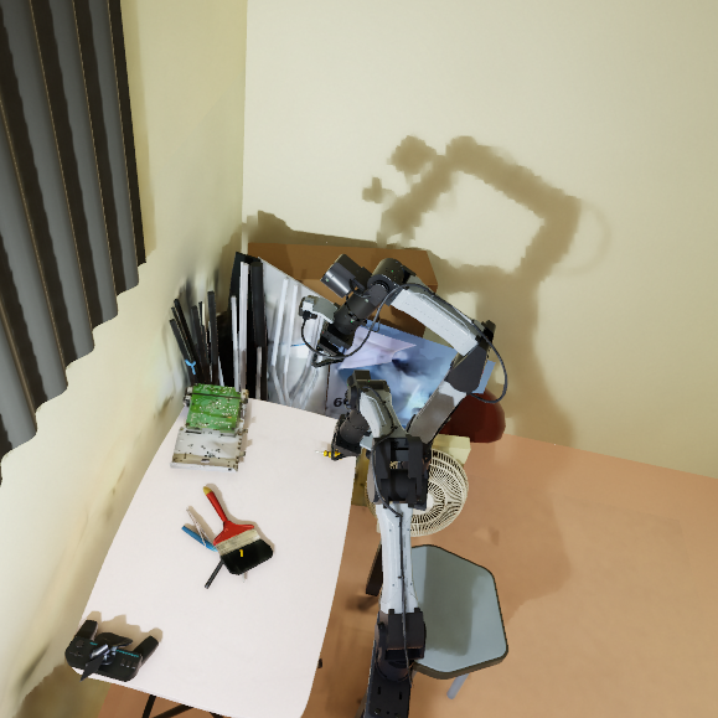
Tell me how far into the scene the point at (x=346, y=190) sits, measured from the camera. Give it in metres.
2.00 meters
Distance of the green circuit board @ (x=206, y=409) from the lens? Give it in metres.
1.57 meters
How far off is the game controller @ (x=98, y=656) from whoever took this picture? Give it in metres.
1.09 meters
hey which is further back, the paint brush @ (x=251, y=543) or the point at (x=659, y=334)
The point at (x=659, y=334)
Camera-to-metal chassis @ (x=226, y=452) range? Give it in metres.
1.51 meters
